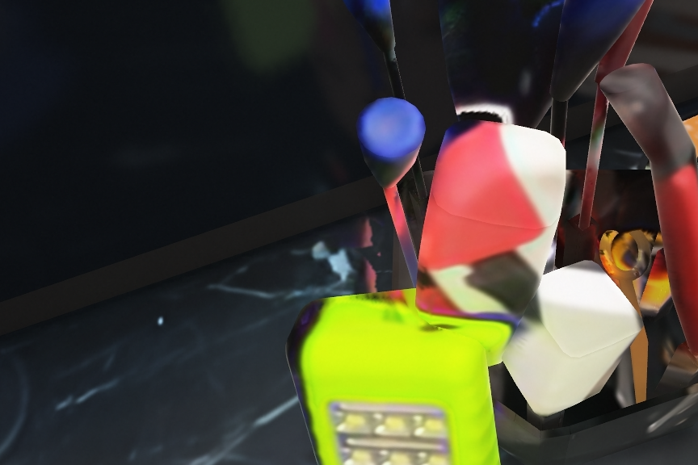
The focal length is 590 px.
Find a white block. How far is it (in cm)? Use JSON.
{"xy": [561, 354], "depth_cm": 15.1}
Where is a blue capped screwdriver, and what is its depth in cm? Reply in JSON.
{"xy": [390, 119], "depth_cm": 15.1}
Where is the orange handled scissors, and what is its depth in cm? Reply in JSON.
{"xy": [645, 249], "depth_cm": 29.1}
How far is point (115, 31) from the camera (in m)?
0.22
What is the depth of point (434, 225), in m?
0.14
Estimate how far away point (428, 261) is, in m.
0.15
